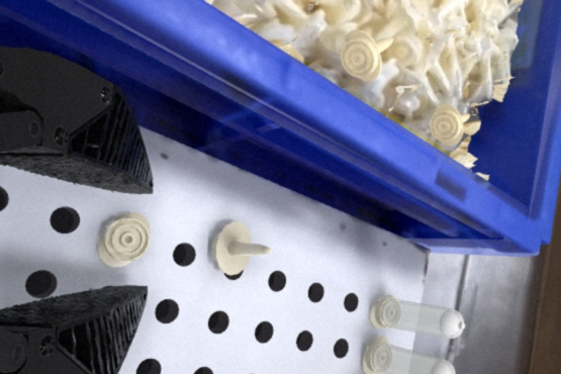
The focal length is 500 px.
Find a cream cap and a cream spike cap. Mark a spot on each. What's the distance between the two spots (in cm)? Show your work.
Cream cap: pixel (359, 62), depth ≈ 22.2 cm
Cream spike cap: pixel (120, 240), depth ≈ 19.4 cm
Gap in the image plane ≈ 12.1 cm
Depth gap = 22.2 - 19.4 = 2.8 cm
Total distance = sqrt(gap in the image plane^2 + depth gap^2) = sqrt(12.1^2 + 2.8^2) = 12.4 cm
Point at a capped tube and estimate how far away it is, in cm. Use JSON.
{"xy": [402, 365], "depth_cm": 25.1}
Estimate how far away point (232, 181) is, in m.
0.23
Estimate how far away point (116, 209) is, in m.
0.20
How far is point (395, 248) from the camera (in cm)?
29.3
